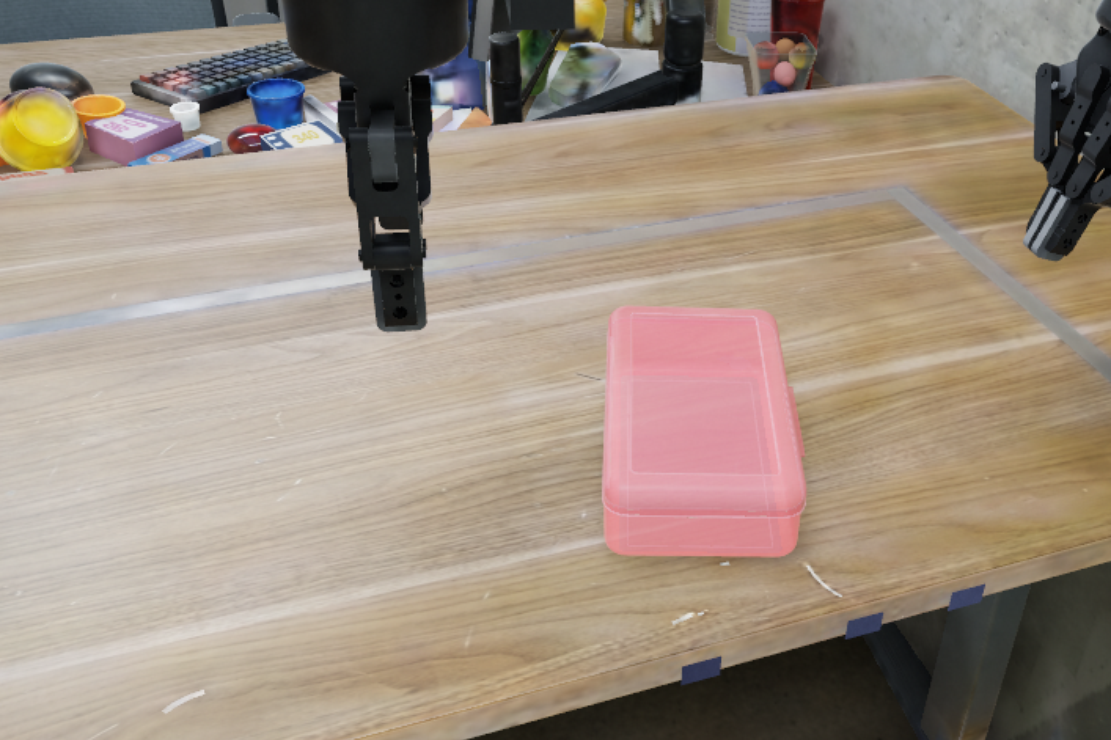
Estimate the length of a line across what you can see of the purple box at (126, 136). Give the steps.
Real size ≈ 11.2 cm
Opposite edges: (89, 149), (178, 120)
Size in the image = √((178 - 89)² + (149 - 120)²) = 94 px
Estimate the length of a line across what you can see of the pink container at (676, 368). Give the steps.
Real size ≈ 12.4 cm
Opposite edges: (603, 431), (801, 431)
Size in the image = 801 - 603 = 198 px
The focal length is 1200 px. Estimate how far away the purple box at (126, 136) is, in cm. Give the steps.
Depth = focal length × real size / size in the image = 1200 × 11.2 / 94 = 143.0 cm
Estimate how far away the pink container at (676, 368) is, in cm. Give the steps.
Depth = focal length × real size / size in the image = 1200 × 12.4 / 198 = 75.2 cm
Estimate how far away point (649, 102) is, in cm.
141.6
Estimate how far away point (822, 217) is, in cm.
110.8
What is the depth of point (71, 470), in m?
0.775
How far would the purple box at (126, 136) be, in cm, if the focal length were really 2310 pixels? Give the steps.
Depth = focal length × real size / size in the image = 2310 × 11.2 / 94 = 275.2 cm
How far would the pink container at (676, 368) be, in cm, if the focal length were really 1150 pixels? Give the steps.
Depth = focal length × real size / size in the image = 1150 × 12.4 / 198 = 72.0 cm
